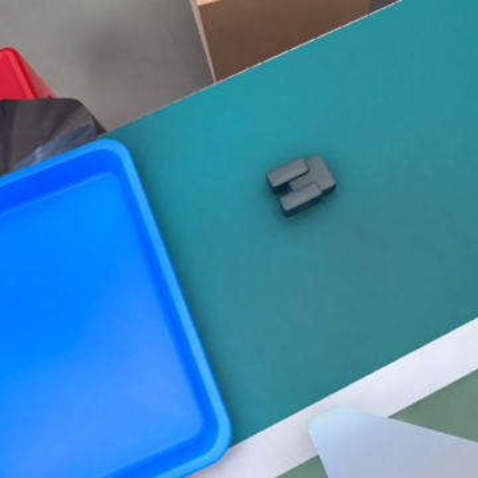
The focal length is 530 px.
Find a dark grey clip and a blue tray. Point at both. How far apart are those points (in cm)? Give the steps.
Dark grey clip: at (312, 182), depth ≈ 53.2 cm
Blue tray: at (1, 310), depth ≈ 52.8 cm
Offset across the image ≈ 33.3 cm
Depth offset = 53.2 - 52.8 = 0.4 cm
Distance = √(offset across the image² + depth offset²) = √(33.3² + 0.4²) = 33.3 cm
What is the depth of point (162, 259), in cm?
51.0
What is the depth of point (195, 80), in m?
1.43
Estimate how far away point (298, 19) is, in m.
1.09
